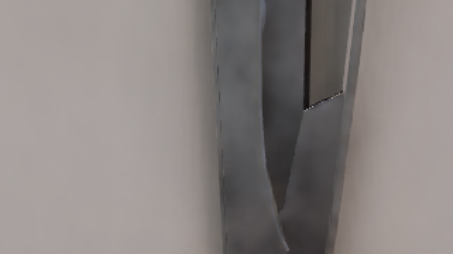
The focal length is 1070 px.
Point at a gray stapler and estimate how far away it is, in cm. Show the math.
Position in the image: (258, 38)
Endpoints: (217, 141), (349, 141)
Apparent size = 349 − 217 = 132 px
Actual size ≈ 2.2 cm
Distance from the camera = focal length × actual size / apparent size = 1070 × 2.2 / 132 = 17.8 cm
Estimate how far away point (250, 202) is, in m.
0.181
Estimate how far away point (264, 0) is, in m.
0.177
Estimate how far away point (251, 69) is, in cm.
17.7
